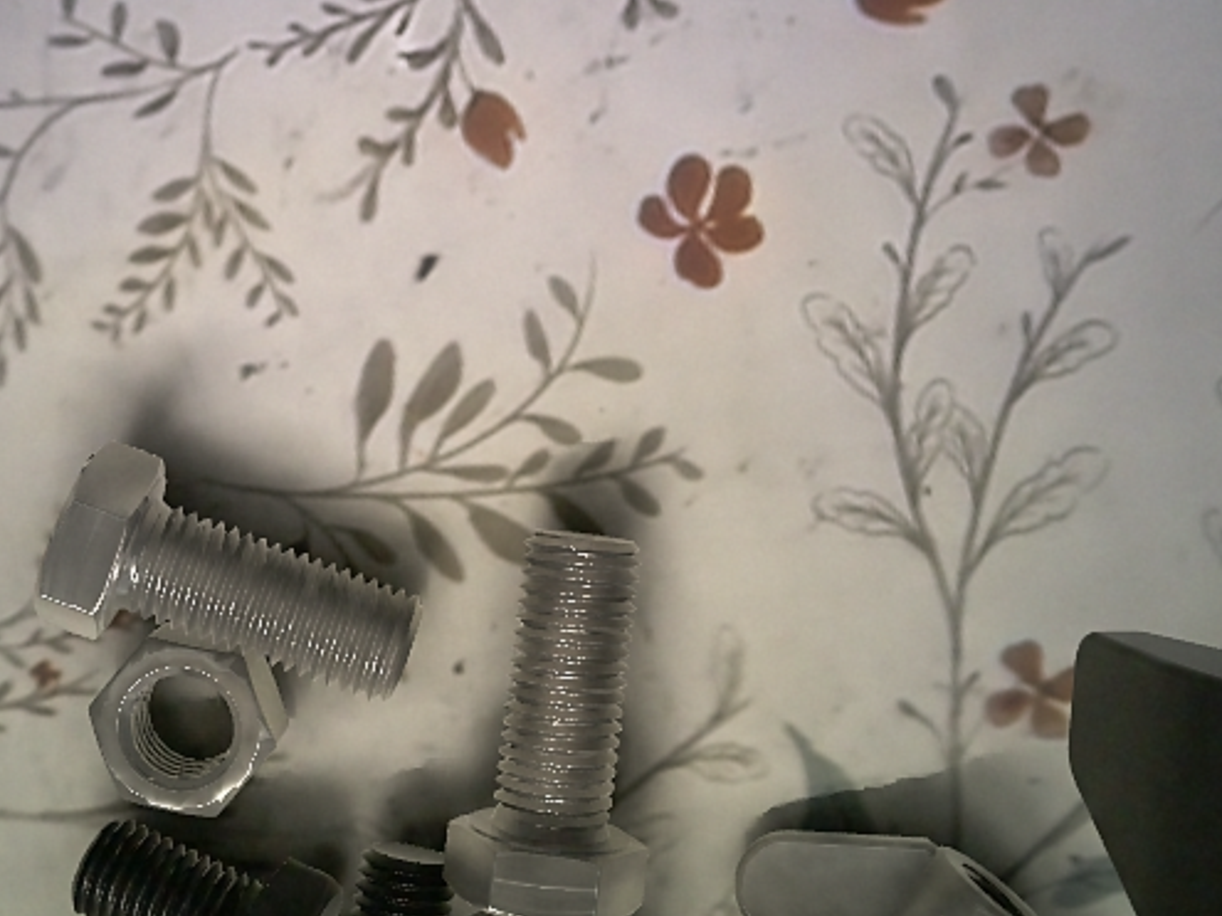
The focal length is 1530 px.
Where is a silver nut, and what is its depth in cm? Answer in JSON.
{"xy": [255, 717], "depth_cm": 20.5}
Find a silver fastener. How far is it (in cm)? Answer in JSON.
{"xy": [825, 887], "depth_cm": 20.7}
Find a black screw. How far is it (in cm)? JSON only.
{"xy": [213, 904], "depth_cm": 20.5}
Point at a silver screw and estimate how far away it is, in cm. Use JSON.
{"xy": [564, 704], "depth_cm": 19.7}
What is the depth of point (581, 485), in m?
0.21
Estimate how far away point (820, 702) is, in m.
0.21
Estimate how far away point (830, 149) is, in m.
0.21
